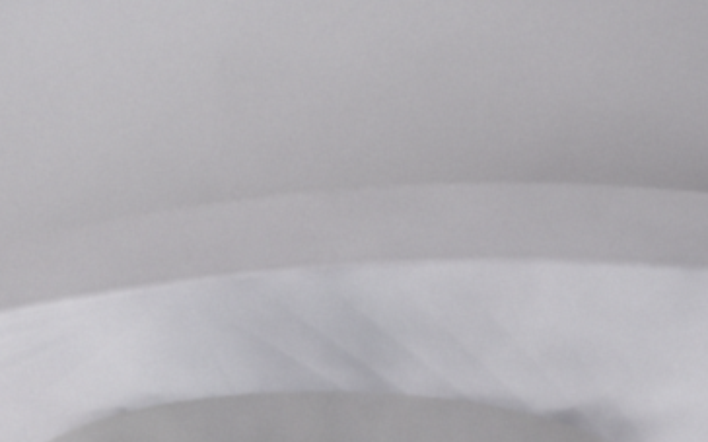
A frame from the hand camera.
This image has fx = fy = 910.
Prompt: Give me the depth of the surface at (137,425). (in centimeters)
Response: 14.2 centimeters

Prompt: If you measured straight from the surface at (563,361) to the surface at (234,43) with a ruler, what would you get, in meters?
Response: 0.166 meters

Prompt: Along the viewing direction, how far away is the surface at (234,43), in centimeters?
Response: 26.5 centimeters

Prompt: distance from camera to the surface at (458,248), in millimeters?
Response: 109 millimeters

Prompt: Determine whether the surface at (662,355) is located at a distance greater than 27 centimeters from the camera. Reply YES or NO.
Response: NO

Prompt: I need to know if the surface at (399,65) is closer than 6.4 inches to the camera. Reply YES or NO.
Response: NO

